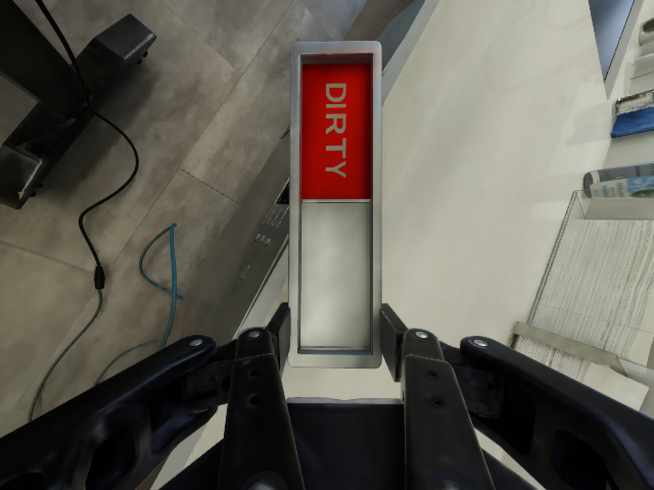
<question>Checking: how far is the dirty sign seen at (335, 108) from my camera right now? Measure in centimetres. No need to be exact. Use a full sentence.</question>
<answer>In this image, the depth of the dirty sign seen at (335, 108) is roughly 13 centimeters.</answer>
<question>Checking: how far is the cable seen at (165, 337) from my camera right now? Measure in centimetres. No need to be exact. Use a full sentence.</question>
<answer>In this image, the depth of the cable seen at (165, 337) is roughly 39 centimeters.</answer>
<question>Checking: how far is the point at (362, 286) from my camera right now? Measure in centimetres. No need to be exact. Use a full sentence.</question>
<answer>In this image, the depth of the point at (362, 286) is roughly 12 centimeters.</answer>
